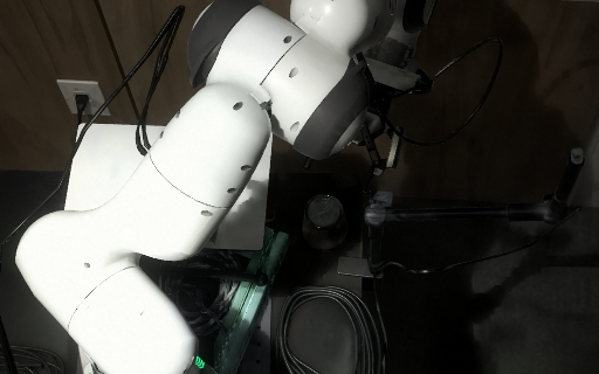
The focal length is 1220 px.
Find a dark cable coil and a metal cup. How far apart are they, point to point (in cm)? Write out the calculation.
Dark cable coil: at (20, 367), depth ≈ 176.2 cm
Metal cup: at (330, 221), depth ≈ 176.8 cm
Gap across the image ≈ 49.7 cm
Depth gap = 176.8 − 176.2 = 0.6 cm
Total distance = √(gap across the image² + depth gap²) = √(49.7² + 0.6²) = 49.7 cm
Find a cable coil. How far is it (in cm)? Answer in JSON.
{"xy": [314, 291], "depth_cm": 178.1}
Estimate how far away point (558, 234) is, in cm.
277.2
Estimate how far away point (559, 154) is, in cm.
254.2
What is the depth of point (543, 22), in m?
2.059
